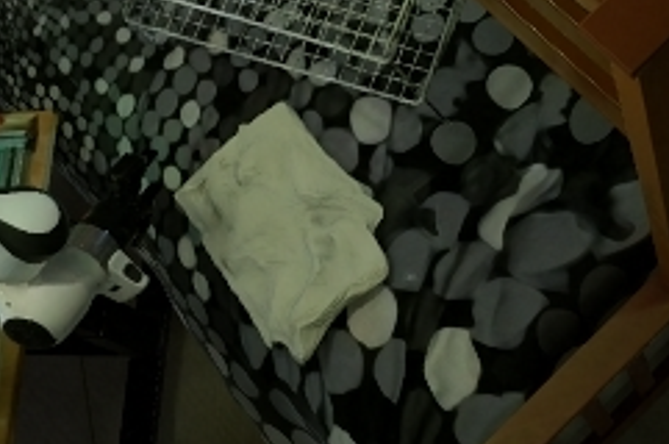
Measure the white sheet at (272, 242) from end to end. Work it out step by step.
Real size: about 27.3 cm
Edge pixels: (227, 284), (348, 174)
Apparent size = sqrt((348 - 227)^2 + (284 - 174)^2) = 164 px
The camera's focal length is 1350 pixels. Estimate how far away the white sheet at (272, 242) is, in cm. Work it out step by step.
Depth = focal length * real size / apparent size = 1350 * 27.3 / 164 = 224.7 cm
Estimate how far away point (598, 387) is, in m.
1.906
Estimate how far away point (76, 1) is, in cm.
249.1
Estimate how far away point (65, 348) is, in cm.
292.4
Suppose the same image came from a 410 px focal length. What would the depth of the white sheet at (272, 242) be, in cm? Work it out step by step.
Depth = focal length * real size / apparent size = 410 * 27.3 / 164 = 68.2 cm
